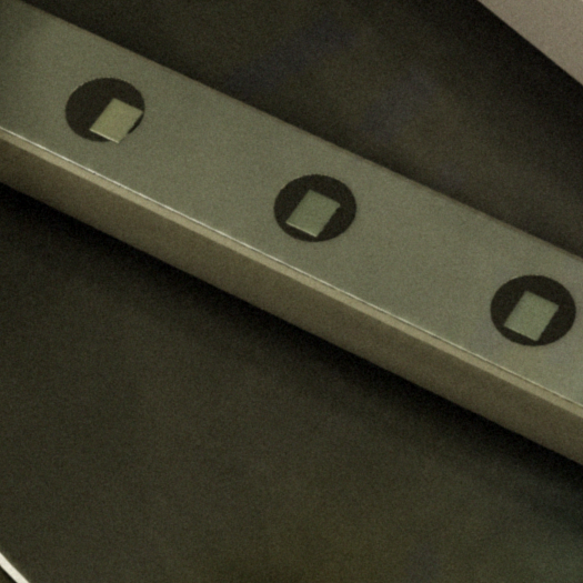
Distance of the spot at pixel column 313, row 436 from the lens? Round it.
55 cm
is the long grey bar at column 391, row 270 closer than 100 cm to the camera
yes
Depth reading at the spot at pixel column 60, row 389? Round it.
56 cm
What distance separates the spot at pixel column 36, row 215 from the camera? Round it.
58 cm
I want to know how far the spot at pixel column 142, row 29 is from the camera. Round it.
61 cm
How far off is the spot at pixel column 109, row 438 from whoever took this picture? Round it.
55 cm
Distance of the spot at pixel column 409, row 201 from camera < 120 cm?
yes
